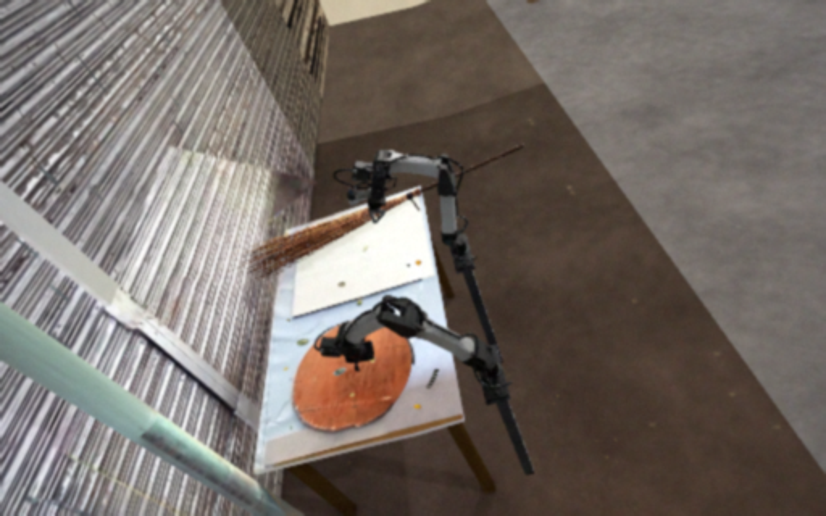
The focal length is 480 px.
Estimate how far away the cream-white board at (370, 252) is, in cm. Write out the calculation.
Physical size ≈ 65.3 cm
Endpoints: (295, 275), (425, 236)
Size in pixels = √((425 − 295)² + (275 − 236)²) = 136 px
Distance from the camera = focal length × physical size / size in pixels = 480 × 65.3 / 136 = 230.5 cm
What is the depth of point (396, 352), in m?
1.804
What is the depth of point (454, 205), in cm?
184.8
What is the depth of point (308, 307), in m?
2.121
